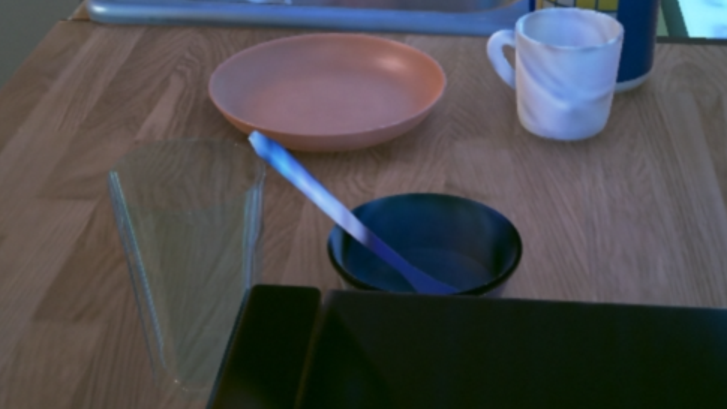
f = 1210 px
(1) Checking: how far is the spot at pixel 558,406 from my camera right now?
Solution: Approx. 12.6 inches.
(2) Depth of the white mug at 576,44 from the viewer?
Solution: Approx. 38.7 inches.
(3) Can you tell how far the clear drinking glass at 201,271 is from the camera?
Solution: Approx. 25.1 inches.
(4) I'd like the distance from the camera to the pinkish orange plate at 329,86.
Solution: Approx. 41.0 inches.
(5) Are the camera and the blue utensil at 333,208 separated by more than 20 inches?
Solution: Yes.
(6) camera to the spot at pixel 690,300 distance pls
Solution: Approx. 30.3 inches.
